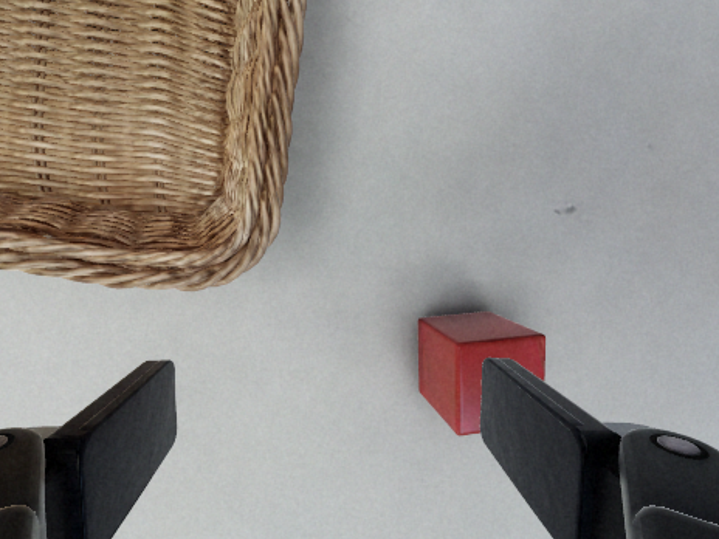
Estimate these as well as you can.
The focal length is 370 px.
The distance from the fingertips to pixel x=699, y=318 is 312 mm.
The along-axis distance from the fingertips to pixel x=219, y=533 works out to 112 mm.
The planar move that aligns the end effector with pixel x=219, y=533 is 65 mm left and 145 mm down.
